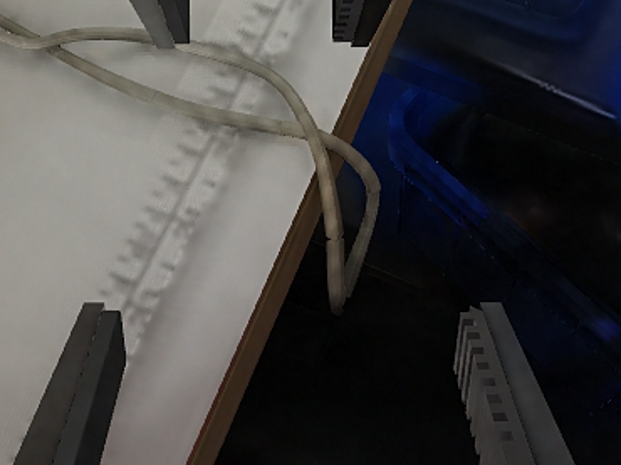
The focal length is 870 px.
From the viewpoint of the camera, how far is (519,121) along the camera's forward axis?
57.1 centimetres

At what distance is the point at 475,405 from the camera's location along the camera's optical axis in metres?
0.137

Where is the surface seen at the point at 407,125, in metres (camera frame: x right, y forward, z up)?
(0.079, 0.721, 0.088)

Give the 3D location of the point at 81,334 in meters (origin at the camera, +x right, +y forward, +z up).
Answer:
(-0.038, 0.141, -0.017)

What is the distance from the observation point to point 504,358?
13.8 centimetres

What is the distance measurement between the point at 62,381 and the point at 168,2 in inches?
2.59

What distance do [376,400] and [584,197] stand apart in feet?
1.225

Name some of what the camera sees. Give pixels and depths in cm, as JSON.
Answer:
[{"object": "grey cord", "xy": [341, 289], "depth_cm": 22.6}]

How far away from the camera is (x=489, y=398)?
0.130 metres

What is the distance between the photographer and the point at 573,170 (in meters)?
0.721

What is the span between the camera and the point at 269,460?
37.29 inches

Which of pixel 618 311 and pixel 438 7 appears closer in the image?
pixel 438 7

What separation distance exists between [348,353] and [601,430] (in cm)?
29.4

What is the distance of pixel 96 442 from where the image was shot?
0.424 feet

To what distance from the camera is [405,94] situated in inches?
28.53

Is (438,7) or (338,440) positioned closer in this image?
(438,7)

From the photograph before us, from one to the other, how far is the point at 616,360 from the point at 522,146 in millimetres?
189

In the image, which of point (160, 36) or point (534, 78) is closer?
point (160, 36)
